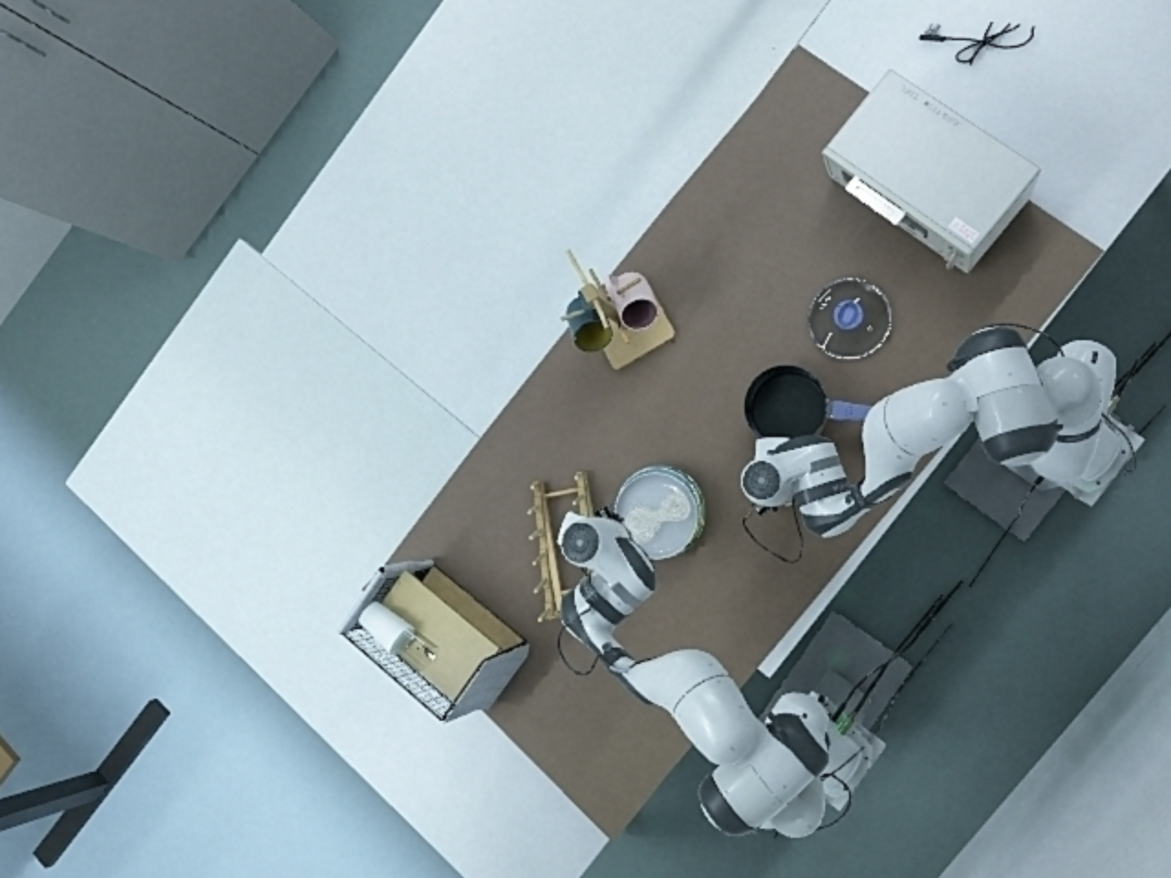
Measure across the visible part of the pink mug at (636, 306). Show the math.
True size ≈ 12.1 cm
Opposite edges: (620, 274), (647, 327)
Size in pixels = √((647 - 620)² + (327 - 274)²) = 59 px
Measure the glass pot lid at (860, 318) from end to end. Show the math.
True size ≈ 17.2 cm
Opposite edges: (807, 318), (891, 318)
Size in pixels = 891 - 807 = 84 px
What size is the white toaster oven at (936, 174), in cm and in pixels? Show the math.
True size ≈ 37.0 cm
Opposite edges: (855, 111), (1006, 228)
Size in pixels = √((1006 - 855)² + (228 - 111)²) = 191 px
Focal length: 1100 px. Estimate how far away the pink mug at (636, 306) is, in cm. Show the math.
Distance = focal length × true size / size in pixels = 1100 × 12.1 / 59 = 225.6 cm
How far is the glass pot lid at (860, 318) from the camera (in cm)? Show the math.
Distance = focal length × true size / size in pixels = 1100 × 17.2 / 84 = 225.2 cm
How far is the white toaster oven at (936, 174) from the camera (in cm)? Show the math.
Distance = focal length × true size / size in pixels = 1100 × 37.0 / 191 = 213.1 cm
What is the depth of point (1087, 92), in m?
2.24
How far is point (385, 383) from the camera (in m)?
2.59
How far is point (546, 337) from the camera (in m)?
2.49
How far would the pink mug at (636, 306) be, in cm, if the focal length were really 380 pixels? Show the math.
Distance = focal length × true size / size in pixels = 380 × 12.1 / 59 = 77.9 cm
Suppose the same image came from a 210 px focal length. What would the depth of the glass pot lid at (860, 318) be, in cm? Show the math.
Distance = focal length × true size / size in pixels = 210 × 17.2 / 84 = 43.0 cm
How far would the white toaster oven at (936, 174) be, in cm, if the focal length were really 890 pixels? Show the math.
Distance = focal length × true size / size in pixels = 890 × 37.0 / 191 = 172.4 cm
